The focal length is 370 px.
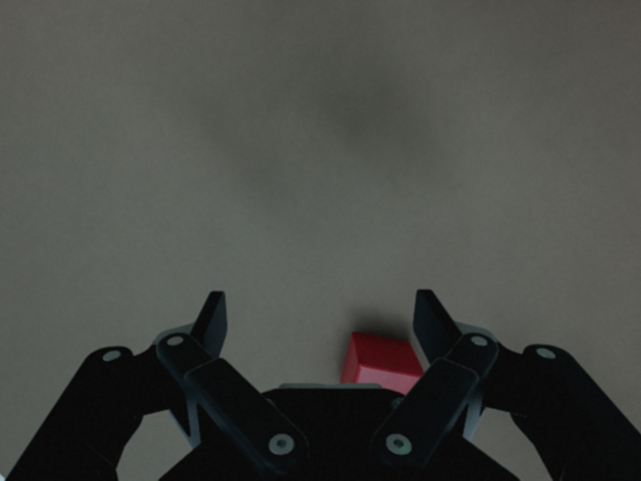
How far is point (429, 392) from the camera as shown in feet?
0.317

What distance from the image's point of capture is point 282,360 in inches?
12.53

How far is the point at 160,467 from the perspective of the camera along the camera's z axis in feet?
1.128

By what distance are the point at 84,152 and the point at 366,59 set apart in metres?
0.219

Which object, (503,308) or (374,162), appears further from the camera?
(503,308)

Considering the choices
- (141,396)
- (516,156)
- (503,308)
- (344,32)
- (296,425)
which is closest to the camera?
(296,425)

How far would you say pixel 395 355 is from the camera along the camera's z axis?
0.940ft

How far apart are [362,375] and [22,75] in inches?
12.82

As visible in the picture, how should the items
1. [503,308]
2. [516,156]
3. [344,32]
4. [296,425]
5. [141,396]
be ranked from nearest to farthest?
[296,425], [141,396], [344,32], [516,156], [503,308]

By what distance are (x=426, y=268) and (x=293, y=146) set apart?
0.140 m

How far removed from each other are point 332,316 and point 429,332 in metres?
0.162

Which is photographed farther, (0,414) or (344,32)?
(0,414)

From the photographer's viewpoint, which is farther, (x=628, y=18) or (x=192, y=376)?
(x=628, y=18)

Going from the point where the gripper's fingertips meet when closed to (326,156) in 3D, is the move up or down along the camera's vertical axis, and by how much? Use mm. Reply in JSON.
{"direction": "up", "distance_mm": 88}

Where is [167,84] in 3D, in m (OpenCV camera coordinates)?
(-0.110, -0.112, 0.264)

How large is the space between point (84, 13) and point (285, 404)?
0.296m

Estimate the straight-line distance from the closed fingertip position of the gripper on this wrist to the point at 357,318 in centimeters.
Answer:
13.7

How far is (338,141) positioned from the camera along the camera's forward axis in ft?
0.904

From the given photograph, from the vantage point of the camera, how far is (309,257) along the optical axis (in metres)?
0.297

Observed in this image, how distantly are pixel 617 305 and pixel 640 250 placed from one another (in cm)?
4.6

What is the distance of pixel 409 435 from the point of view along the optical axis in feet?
0.275

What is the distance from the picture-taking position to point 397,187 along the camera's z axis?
28.5cm

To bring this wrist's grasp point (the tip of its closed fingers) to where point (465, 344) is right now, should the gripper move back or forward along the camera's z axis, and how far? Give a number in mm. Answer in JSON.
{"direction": "back", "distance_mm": 58}

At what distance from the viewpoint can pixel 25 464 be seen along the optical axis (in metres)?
0.078

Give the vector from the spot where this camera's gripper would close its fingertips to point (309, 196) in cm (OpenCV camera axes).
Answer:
(-0.8, -5.9, 10.3)

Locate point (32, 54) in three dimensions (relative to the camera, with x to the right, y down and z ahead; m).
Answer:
(-0.206, -0.133, 0.257)

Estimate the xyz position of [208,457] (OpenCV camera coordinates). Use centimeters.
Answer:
(-2.5, 4.9, 8.4)
